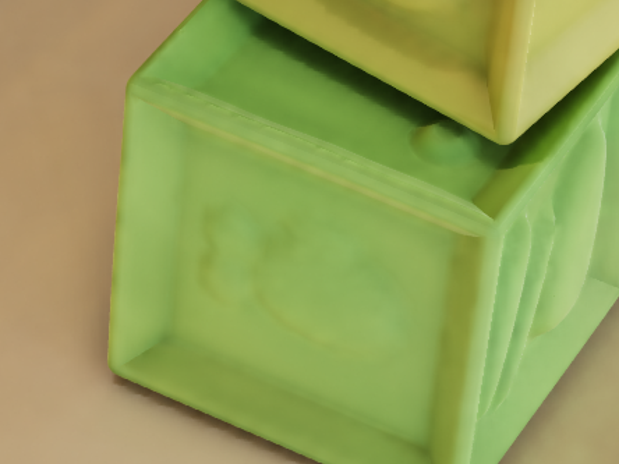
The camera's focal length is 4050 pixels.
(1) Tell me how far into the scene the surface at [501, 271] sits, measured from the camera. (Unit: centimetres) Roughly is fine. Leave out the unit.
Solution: 52
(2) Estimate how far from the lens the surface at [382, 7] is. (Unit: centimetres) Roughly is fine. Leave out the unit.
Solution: 52
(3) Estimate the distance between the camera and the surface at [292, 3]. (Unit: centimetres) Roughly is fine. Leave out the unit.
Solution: 52
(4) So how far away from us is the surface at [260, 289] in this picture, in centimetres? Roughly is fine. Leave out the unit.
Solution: 53
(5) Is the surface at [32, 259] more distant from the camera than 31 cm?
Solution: Yes
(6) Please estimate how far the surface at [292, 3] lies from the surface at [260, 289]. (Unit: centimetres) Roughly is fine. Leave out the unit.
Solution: 4
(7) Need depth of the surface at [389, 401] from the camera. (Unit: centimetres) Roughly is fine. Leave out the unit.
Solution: 54
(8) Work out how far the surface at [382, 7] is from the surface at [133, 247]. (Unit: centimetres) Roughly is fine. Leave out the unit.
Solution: 5
